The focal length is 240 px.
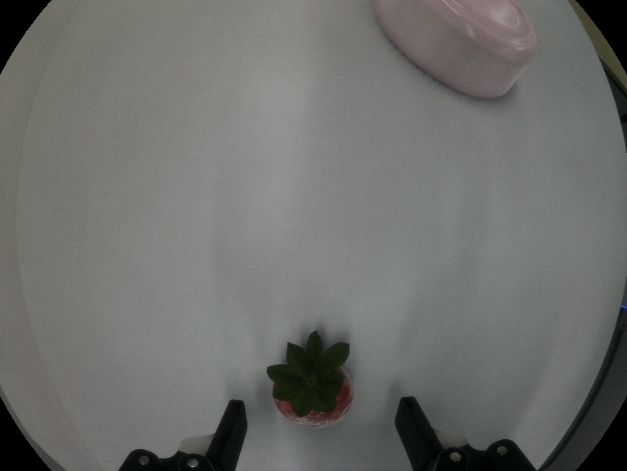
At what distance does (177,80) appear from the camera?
0.374 ft

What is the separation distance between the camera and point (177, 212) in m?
0.120

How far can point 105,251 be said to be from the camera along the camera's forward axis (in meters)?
0.121

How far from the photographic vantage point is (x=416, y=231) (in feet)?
0.400

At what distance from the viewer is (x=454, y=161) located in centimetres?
11.9

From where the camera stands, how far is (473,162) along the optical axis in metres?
0.119

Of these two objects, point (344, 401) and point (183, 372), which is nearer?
point (344, 401)

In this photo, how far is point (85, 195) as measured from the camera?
0.118 meters

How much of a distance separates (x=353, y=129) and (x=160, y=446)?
0.994 feet

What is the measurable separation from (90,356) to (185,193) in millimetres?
176

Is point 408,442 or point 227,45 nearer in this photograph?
point 408,442

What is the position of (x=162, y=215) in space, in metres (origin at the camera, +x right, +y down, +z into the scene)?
(-0.086, -0.011, 0.120)

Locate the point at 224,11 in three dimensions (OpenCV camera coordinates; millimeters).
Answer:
(-62, -156, 110)

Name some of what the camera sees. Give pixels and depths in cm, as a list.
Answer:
- red strawberry [308, 380]: 9.4 cm

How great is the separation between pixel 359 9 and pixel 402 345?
0.219m

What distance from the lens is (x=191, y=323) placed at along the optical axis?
124mm

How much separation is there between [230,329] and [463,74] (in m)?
0.201
